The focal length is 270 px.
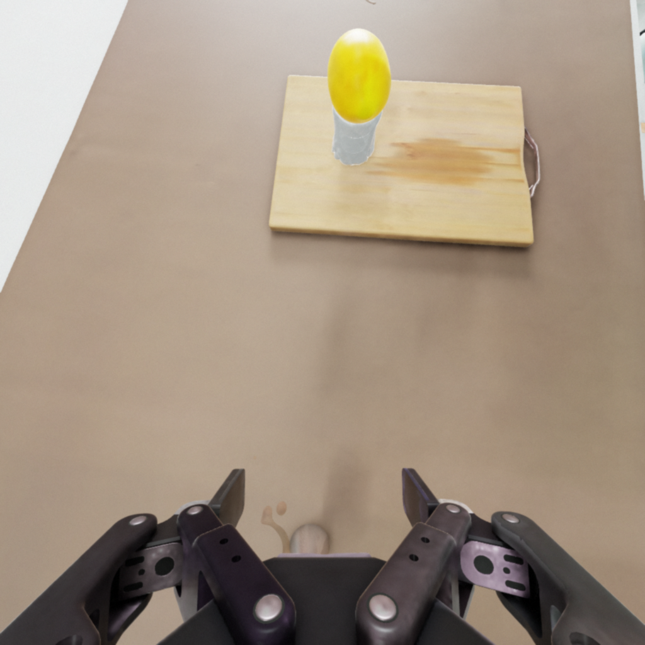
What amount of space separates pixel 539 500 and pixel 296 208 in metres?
0.430

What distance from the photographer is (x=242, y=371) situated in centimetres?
31.6

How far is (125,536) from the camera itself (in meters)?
0.089

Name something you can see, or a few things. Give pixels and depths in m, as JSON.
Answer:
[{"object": "wooden cutting board", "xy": [475, 144], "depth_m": 0.360}, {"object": "yellow lemon", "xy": [359, 80], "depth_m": 0.252}]

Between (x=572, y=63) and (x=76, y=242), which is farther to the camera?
(x=572, y=63)

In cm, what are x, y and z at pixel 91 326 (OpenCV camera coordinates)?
(-28.1, 0.5, 32.7)

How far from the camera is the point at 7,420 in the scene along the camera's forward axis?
12.05 inches

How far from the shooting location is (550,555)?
0.079 meters

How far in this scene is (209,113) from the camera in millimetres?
391

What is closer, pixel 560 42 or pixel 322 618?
pixel 322 618

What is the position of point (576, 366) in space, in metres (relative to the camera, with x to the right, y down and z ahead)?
(0.295, 0.051, 0.314)

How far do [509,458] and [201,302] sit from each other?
1.299ft

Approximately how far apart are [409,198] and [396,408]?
0.262 meters

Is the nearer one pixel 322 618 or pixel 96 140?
pixel 322 618

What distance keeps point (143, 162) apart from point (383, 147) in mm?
332

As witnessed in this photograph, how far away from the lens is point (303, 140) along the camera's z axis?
0.364m

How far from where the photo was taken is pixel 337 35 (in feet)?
1.373

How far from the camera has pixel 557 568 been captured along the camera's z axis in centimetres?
7.5
